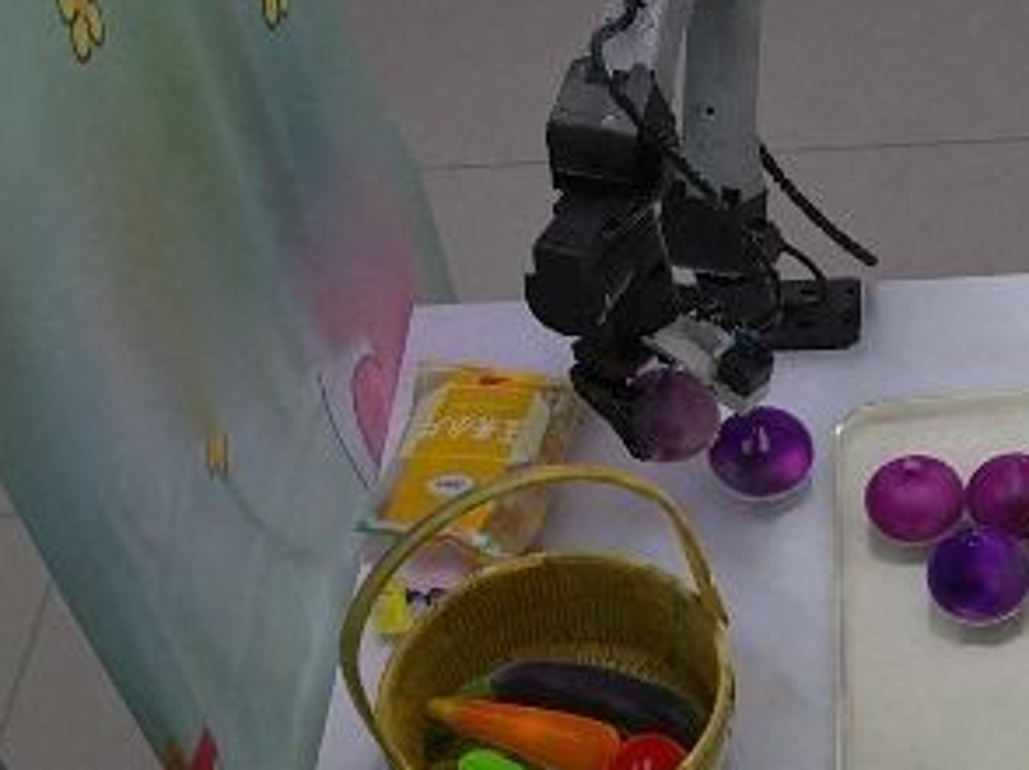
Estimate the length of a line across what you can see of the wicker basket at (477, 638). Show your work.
Real span ≈ 25.5 cm
Endpoints: (385, 761), (720, 593)
Span in the image = √((720 - 385)² + (761 - 593)²) = 375 px
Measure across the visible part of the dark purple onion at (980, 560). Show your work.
Real span ≈ 7.1 cm
Endpoints: (980, 525), (980, 622)
Span in the image = 622 - 525 = 97 px
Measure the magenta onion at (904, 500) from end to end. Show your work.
Real span ≈ 7.4 cm
Endpoints: (865, 500), (965, 500)
Span in the image = 965 - 865 = 100 px
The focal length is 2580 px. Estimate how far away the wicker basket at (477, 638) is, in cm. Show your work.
Depth = focal length × real span / span in the image = 2580 × 25.5 / 375 = 175.4 cm
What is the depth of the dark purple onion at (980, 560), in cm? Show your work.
Depth = focal length × real span / span in the image = 2580 × 7.1 / 97 = 188.8 cm
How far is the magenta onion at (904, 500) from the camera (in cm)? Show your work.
Depth = focal length × real span / span in the image = 2580 × 7.4 / 100 = 190.9 cm
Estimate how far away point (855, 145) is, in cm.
340.9
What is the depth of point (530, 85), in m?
3.559
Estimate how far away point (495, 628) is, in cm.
188.6
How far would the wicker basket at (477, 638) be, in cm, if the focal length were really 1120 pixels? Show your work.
Depth = focal length × real span / span in the image = 1120 × 25.5 / 375 = 76.2 cm
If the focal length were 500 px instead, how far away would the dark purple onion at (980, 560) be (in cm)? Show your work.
Depth = focal length × real span / span in the image = 500 × 7.1 / 97 = 36.6 cm
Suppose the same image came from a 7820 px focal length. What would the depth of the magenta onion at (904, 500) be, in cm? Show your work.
Depth = focal length × real span / span in the image = 7820 × 7.4 / 100 = 578.7 cm
